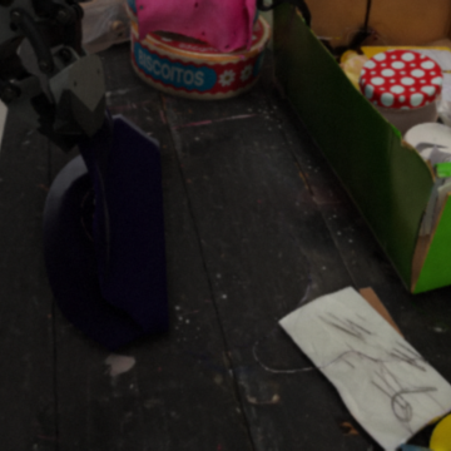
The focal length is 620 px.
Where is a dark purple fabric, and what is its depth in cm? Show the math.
Position in the image: (84, 259)
Opposite edges: (42, 231), (163, 226)
Size in pixels = sqrt((163 - 42)**2 + (231 - 226)**2) = 121 px
Physical size ~ 8.7 cm
Depth = focal length * physical size / size in pixels = 620 * 8.7 / 121 = 44.6 cm
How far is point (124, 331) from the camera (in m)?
0.386
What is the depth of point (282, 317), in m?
0.417
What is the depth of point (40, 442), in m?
0.335
